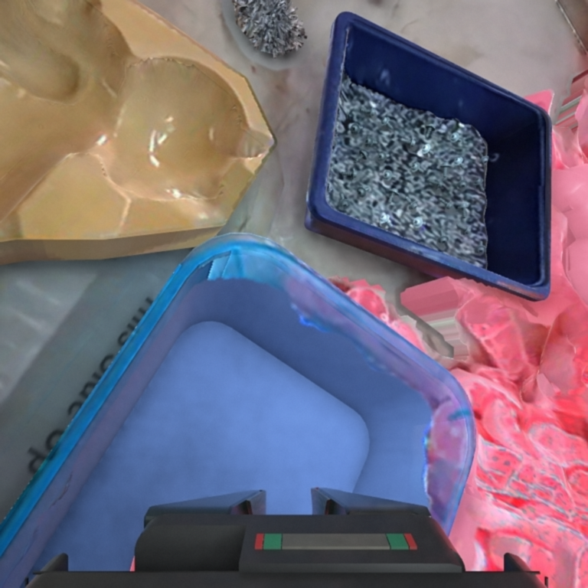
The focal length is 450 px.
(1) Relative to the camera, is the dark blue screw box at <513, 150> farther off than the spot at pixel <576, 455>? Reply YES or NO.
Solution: YES
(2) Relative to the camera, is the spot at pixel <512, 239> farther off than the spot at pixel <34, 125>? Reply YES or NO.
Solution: YES
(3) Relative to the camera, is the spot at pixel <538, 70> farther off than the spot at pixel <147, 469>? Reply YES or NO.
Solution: YES
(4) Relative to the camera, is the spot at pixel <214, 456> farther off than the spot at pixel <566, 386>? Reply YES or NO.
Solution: NO
